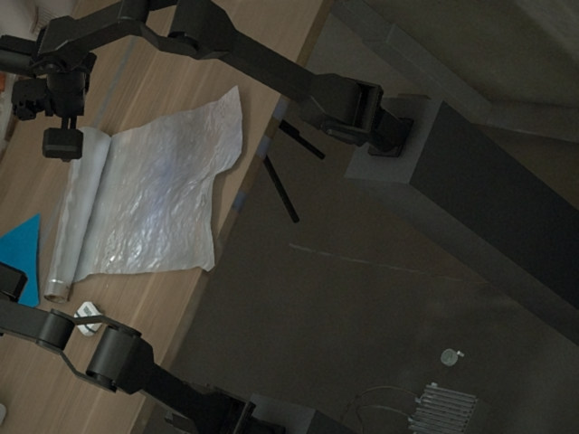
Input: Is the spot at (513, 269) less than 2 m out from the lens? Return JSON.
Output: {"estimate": false}
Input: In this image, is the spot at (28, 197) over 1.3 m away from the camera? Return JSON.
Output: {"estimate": true}
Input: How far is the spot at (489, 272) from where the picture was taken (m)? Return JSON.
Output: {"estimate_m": 2.69}
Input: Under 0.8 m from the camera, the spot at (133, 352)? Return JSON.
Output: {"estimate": false}
